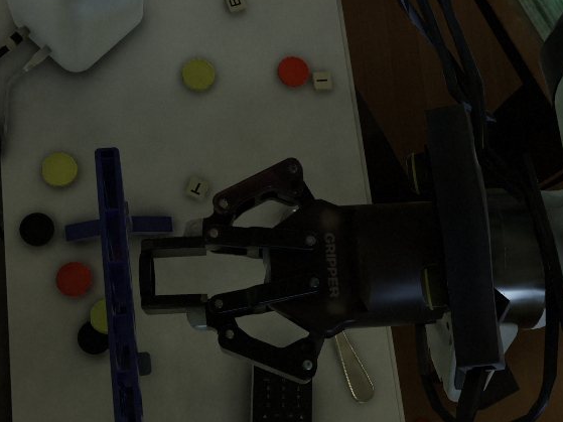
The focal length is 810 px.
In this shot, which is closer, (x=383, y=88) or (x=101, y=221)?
(x=101, y=221)

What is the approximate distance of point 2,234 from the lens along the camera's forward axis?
0.865m

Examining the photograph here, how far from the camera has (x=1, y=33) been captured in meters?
0.805

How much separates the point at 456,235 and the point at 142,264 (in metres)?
0.185

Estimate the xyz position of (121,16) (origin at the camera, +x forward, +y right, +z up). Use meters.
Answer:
(0.766, -0.151, 0.184)

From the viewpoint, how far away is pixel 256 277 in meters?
0.783

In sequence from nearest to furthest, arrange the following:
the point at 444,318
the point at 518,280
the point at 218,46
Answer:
the point at 518,280, the point at 444,318, the point at 218,46

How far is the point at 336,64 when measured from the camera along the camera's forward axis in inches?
33.62

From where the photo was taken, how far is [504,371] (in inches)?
51.15

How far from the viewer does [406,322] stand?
47.9cm

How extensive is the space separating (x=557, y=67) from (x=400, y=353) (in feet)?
3.417

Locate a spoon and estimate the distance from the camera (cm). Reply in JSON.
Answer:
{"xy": [365, 388], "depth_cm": 77.0}

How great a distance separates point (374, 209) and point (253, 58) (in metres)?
0.403

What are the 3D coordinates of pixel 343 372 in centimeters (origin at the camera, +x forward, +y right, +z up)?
(77.0, 5.9, -15.3)

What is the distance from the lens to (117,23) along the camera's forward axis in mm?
771

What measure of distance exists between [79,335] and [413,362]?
816 mm

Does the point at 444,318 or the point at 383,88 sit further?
the point at 383,88

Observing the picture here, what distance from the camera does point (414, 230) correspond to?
0.461 meters
